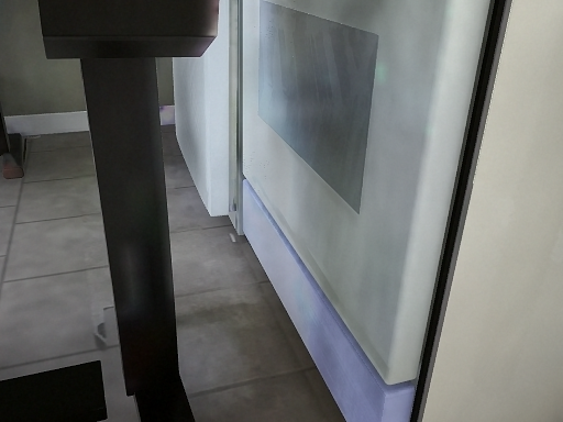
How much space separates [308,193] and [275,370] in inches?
14.33

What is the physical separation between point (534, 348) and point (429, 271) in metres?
0.237

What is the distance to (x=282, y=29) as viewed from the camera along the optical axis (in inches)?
34.77

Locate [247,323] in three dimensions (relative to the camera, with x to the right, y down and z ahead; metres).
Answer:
(-0.072, 0.242, 1.109)

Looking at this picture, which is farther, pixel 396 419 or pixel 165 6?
pixel 396 419

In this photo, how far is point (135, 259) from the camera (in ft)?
2.162

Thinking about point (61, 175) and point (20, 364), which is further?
point (61, 175)

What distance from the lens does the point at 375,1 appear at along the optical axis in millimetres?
579

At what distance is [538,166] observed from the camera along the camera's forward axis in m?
0.557

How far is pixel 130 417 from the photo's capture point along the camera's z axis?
0.877 meters

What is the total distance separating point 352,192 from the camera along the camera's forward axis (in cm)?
69.0

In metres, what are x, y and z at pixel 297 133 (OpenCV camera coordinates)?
(0.027, -0.130, 0.868)

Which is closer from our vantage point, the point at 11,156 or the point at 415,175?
the point at 415,175

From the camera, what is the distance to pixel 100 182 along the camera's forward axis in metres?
0.600

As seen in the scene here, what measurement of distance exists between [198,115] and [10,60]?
3.742 ft

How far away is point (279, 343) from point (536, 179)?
0.644m

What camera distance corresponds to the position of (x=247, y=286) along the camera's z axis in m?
1.234
